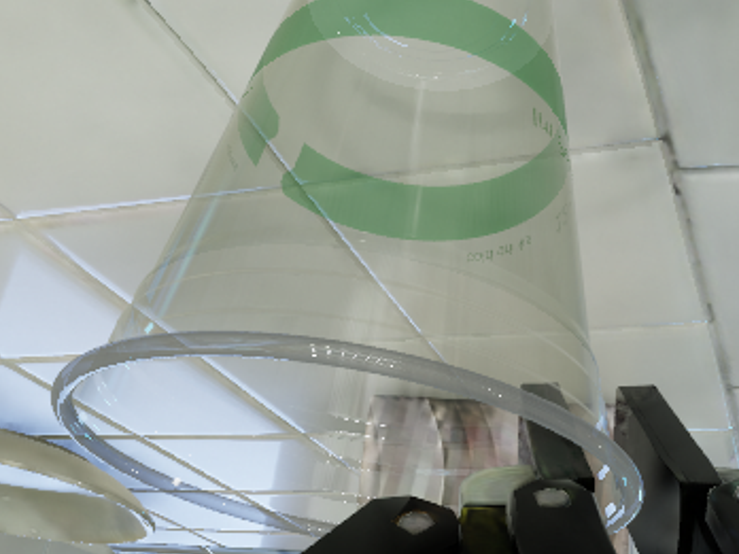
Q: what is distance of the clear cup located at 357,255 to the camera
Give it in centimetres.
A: 12.7 cm
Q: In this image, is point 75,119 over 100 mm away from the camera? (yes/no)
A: yes
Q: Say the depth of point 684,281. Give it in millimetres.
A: 308 mm
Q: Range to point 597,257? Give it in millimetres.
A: 302 mm
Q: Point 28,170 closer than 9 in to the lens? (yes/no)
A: no
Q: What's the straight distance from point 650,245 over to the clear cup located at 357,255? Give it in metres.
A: 0.187 m
